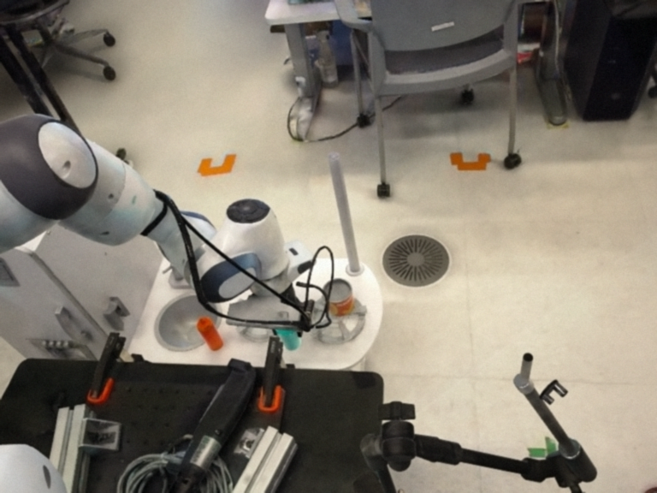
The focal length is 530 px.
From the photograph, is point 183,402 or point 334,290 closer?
point 183,402

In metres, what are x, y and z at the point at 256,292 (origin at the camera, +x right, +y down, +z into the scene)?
(-0.130, 0.082, 0.960)

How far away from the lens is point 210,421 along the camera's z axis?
2.346ft

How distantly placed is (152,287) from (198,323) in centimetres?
27.0

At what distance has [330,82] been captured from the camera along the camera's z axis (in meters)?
2.577

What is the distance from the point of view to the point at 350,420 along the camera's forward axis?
2.431 ft

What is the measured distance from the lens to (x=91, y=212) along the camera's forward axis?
63.4 cm

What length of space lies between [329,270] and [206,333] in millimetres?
336

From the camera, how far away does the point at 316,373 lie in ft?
2.603

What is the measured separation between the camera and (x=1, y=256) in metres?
0.946

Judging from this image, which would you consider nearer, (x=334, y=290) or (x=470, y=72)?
(x=334, y=290)

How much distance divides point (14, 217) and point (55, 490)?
26.5 cm

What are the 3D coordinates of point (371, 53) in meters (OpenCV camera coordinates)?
(0.139, -0.621, 1.721)

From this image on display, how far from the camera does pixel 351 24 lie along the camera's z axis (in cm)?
165.5

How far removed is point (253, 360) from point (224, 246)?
16.38 inches

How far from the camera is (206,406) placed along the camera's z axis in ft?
2.536

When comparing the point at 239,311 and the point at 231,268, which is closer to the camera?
the point at 231,268
